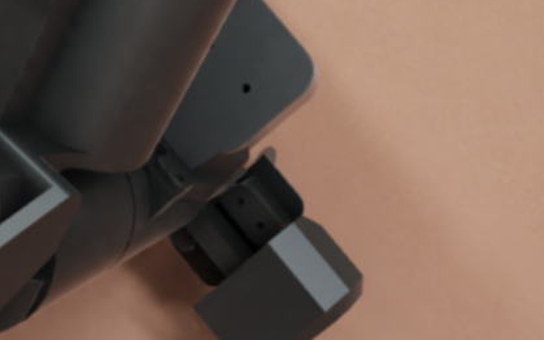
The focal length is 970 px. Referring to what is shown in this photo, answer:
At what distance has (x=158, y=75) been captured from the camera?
255 mm

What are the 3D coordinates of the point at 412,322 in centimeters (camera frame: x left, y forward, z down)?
(-6.5, 45.2, 7.1)

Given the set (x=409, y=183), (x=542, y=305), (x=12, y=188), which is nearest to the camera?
(x=12, y=188)

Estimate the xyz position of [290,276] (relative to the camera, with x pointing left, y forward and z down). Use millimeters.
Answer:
(-7, 362, 40)

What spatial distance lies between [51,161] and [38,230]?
0.022m

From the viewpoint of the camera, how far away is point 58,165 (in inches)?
10.05

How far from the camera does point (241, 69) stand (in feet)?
1.089

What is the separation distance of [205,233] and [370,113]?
165 millimetres

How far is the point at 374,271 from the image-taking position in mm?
465

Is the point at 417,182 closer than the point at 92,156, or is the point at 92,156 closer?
the point at 92,156

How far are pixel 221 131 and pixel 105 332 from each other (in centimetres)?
15.4

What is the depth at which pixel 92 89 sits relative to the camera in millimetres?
251

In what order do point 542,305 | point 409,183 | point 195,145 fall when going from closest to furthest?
point 195,145
point 542,305
point 409,183

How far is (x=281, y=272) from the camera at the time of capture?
36.3cm

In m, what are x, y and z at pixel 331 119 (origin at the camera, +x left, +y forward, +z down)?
(-0.031, 0.510, -0.026)

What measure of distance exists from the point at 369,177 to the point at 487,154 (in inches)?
2.49

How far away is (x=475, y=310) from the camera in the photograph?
1.497 ft

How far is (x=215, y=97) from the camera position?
1.092ft

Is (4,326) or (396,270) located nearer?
(4,326)

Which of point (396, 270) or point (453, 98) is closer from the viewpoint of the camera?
point (396, 270)

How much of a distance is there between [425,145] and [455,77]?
0.160 ft

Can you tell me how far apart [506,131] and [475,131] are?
0.017 meters

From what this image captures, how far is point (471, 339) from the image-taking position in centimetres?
44.9
